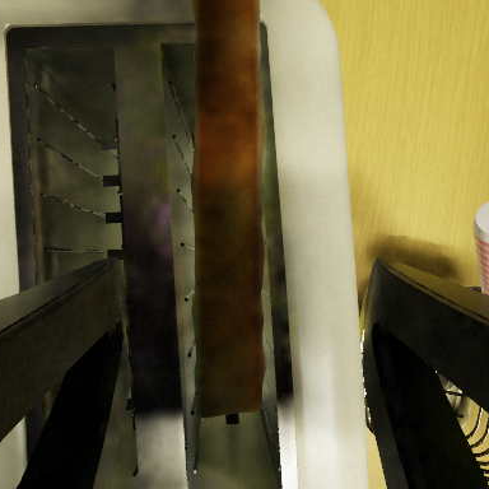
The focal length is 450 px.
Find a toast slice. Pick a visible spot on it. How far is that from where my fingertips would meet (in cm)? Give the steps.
Where the fingertips would meet: at (242, 291), depth ≈ 8.3 cm
Toast slice: at (231, 186), depth ≈ 10.5 cm
Forward = object depth − fingertip depth = 10.5 − 8.3 = 2.2 cm
Right of the fingertips ≈ -0.2 cm
Down from the fingertips ≈ -2.2 cm
Distance = √(forward² + right² + down²) = √(2.2² + (-0.2)² + (-2.2)²) = 3.1 cm
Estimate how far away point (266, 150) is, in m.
0.139
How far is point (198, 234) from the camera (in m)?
0.105
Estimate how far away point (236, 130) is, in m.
0.106
